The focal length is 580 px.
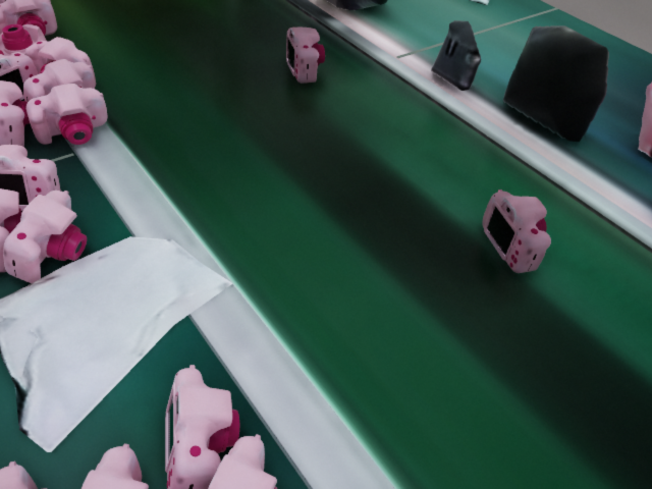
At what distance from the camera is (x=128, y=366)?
1.578 feet

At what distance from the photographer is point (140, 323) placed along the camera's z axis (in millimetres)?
510

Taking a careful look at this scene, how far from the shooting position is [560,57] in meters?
0.710

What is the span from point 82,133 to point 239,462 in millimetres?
458

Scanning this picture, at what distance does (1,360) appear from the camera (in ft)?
1.568

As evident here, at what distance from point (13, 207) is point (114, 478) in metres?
0.291

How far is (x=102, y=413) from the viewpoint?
45.2 cm

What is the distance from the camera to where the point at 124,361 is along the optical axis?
1.586 feet

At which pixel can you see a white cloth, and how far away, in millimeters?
(65, 370), 473 millimeters

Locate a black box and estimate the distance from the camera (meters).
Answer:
[552, 54], 0.716 meters

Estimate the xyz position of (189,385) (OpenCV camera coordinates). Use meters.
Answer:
(-0.095, 0.098, 0.405)

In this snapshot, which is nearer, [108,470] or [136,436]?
[108,470]

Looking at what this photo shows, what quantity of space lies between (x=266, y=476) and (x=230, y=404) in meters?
0.059

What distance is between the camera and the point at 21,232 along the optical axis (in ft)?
1.655

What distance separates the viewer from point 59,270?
1.782ft

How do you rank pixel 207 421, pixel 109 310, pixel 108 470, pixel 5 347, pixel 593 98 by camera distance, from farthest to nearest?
1. pixel 593 98
2. pixel 109 310
3. pixel 5 347
4. pixel 207 421
5. pixel 108 470

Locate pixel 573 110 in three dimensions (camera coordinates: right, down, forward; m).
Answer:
(0.312, -0.169, 0.733)

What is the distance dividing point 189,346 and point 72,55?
444 millimetres

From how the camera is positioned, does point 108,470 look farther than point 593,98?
No
